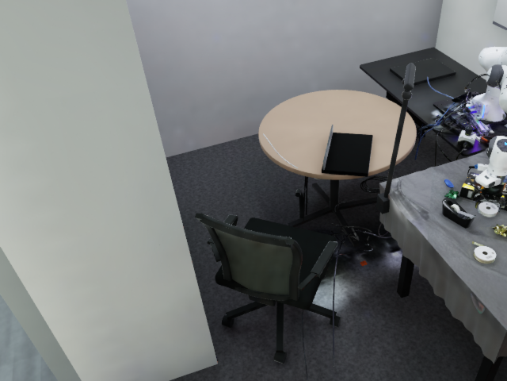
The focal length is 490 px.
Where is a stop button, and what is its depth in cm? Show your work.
Position in the image: (468, 140)
Edges: (464, 146), (470, 125)
Size in pixels = sqrt((470 - 464)^2 + (146 - 125)^2) = 22 px
Physical size ≈ 11.2 cm
Depth = focal length * physical size / size in pixels = 490 * 11.2 / 22 = 249.5 cm
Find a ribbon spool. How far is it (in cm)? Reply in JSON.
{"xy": [478, 254], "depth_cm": 200.6}
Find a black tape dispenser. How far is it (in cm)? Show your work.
Position in the image: (466, 221)
Edges: (442, 203), (472, 222)
Size in pixels = sqrt((472 - 442)^2 + (222 - 203)^2) = 36 px
Physical size ≈ 15.0 cm
Depth = focal length * physical size / size in pixels = 490 * 15.0 / 36 = 204.2 cm
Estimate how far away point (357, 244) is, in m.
3.078
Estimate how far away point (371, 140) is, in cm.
271.7
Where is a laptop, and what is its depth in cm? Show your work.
Position in the image: (347, 152)
Edges: (326, 148), (370, 157)
Size in pixels = sqrt((370 - 326)^2 + (157 - 148)^2) = 45 px
Physical size ≈ 23.9 cm
Depth = focal length * physical size / size in pixels = 490 * 23.9 / 45 = 260.2 cm
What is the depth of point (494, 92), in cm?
256.5
